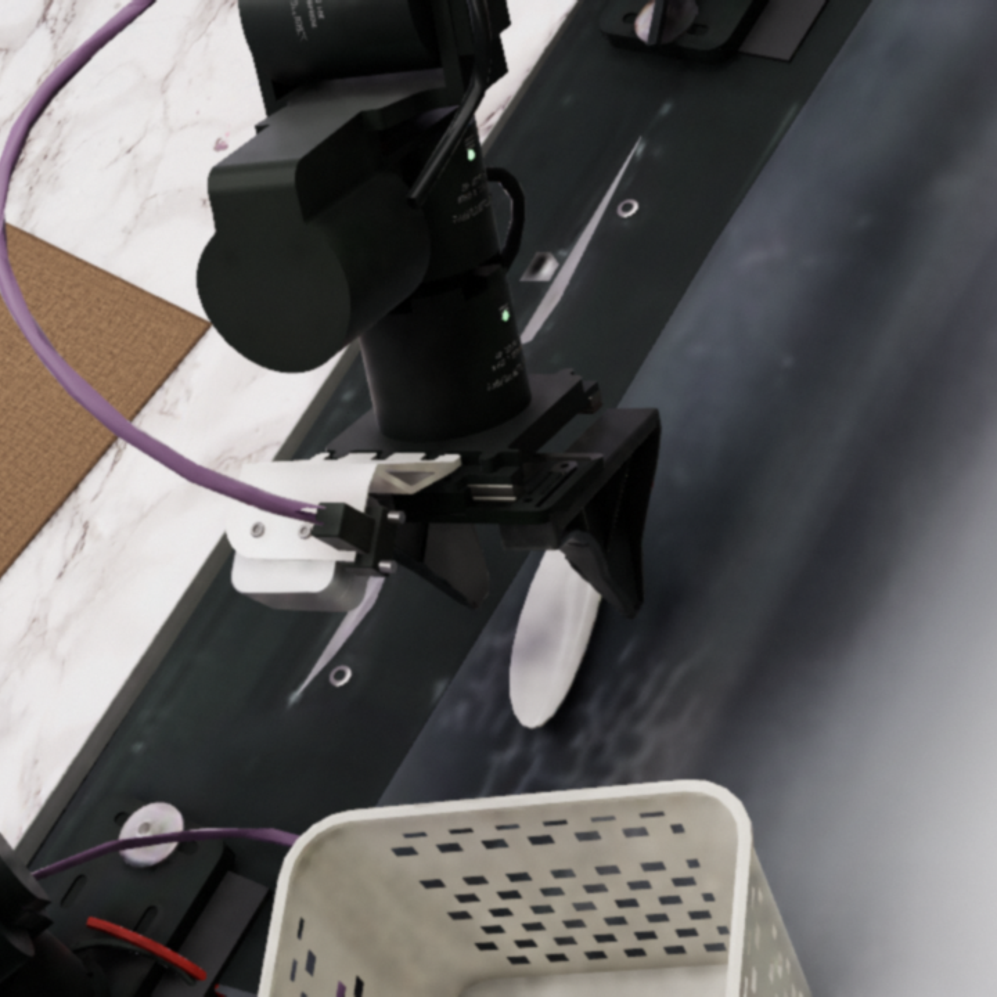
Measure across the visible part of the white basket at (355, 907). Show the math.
Real size ≈ 17.3 cm
Edges: (277, 888), (769, 888)
Size in pixels = 769 - 277 = 492 px
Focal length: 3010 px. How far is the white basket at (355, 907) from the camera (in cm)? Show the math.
Distance = focal length · real size / size in pixels = 3010 · 17.3 / 492 = 105.8 cm
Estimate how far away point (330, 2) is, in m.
1.011
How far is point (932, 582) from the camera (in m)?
1.117
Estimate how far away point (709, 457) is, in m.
1.196
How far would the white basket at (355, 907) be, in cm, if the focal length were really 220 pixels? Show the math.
Distance = focal length · real size / size in pixels = 220 · 17.3 / 492 = 7.7 cm
